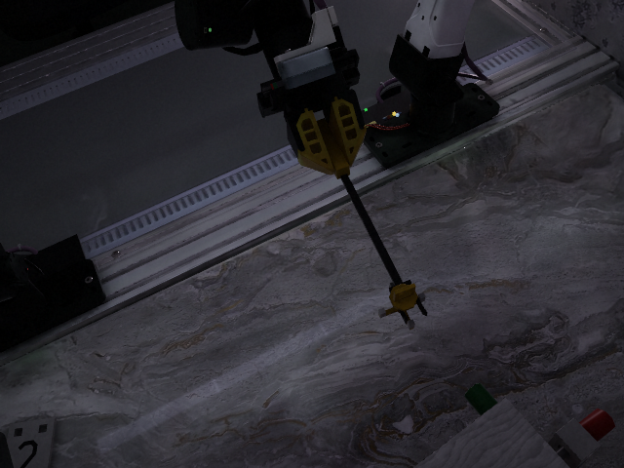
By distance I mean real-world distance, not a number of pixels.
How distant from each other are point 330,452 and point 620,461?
28.7 centimetres

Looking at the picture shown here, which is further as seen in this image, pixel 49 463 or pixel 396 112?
pixel 396 112

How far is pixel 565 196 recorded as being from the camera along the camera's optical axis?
778 millimetres

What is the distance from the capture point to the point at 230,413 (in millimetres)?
656

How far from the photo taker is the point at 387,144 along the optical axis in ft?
2.783

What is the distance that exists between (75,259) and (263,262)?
257 mm

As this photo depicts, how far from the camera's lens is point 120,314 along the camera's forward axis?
2.446 feet

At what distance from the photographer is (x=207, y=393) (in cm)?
67.3

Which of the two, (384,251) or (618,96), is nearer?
(384,251)

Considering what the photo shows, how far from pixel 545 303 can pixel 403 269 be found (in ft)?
0.556

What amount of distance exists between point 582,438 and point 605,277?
30.5cm

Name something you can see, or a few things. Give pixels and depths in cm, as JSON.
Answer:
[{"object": "red cylinder", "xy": [601, 422], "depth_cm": 46.5}, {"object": "small yellow toy", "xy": [406, 296], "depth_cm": 49.1}]

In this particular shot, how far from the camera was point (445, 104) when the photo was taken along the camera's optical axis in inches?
31.03

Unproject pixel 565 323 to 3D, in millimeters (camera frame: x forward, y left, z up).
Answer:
(675, -289, -101)

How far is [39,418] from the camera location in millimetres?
677

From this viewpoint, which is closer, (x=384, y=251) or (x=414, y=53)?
(x=384, y=251)

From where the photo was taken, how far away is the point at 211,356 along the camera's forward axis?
2.293 ft

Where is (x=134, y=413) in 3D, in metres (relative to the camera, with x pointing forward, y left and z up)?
(0.668, 0.200, -0.202)
